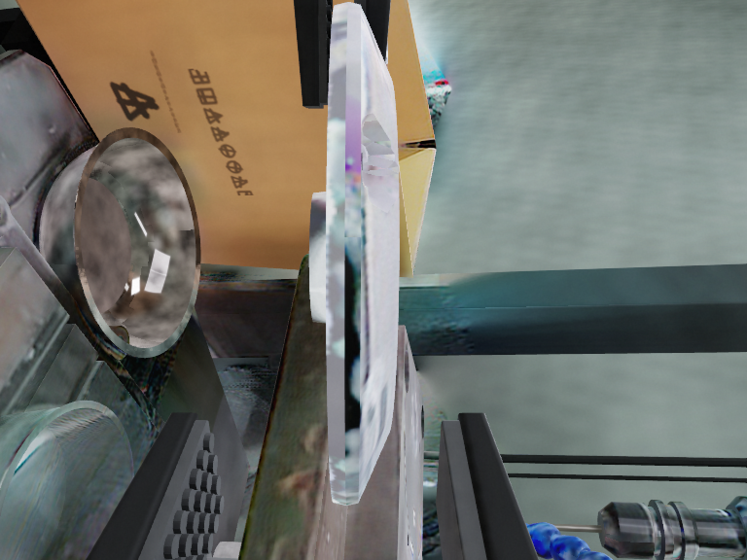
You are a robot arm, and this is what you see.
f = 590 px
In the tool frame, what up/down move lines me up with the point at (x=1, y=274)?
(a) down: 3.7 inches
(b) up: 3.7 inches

(a)

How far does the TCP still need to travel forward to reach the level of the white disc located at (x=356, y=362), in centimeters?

1.5 centimeters

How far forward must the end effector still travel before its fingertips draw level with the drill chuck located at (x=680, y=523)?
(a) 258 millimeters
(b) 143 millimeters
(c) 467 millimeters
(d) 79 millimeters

(b)

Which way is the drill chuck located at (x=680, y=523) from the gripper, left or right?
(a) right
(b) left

(a)

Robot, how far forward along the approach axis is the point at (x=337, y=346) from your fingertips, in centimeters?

1.5 centimeters

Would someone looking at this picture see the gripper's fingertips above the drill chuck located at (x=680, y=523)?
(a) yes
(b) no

(a)

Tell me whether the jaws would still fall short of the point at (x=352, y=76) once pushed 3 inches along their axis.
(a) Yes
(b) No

(b)

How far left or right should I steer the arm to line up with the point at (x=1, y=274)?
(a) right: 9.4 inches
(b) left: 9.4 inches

(b)

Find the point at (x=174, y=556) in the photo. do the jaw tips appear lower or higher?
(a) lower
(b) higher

(b)

